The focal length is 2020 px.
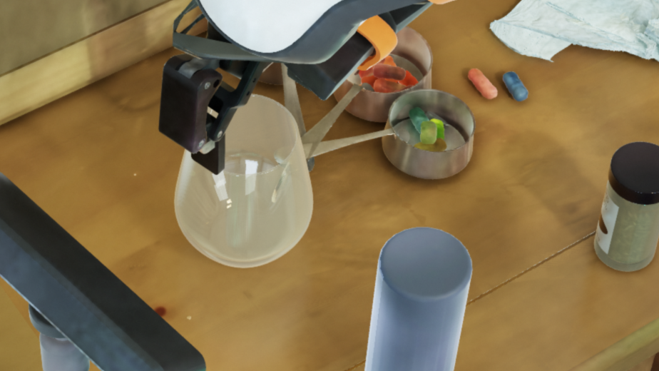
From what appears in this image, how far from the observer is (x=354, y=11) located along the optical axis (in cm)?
92.9

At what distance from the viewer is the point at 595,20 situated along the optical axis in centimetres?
150.3

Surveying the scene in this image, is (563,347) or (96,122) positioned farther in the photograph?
(96,122)

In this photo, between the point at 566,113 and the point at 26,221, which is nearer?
the point at 26,221

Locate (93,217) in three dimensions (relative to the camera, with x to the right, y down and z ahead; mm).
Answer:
(-161, 22, 1378)

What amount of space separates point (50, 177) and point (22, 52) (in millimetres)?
88

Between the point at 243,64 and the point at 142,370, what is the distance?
0.797ft

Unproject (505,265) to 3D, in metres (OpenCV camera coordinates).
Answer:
(0.119, 0.054, 1.366)

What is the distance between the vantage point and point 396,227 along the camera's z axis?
138.3 cm

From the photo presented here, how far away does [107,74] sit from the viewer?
1.455m

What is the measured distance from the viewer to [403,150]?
1394mm

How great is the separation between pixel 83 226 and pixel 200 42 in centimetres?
32.2

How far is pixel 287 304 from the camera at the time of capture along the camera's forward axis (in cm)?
133.9

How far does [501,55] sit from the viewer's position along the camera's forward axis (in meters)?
1.488

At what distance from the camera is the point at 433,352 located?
70.6 centimetres

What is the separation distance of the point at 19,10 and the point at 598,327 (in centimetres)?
44.4

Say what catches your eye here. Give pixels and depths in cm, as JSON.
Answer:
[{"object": "spice jar", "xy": [627, 232], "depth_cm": 133.2}, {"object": "red jelly sweet", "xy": [382, 73], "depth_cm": 144.3}, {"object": "light blue cloth", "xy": [637, 3], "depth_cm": 151.5}]

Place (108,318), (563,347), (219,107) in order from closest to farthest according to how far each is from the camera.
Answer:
(108,318), (219,107), (563,347)
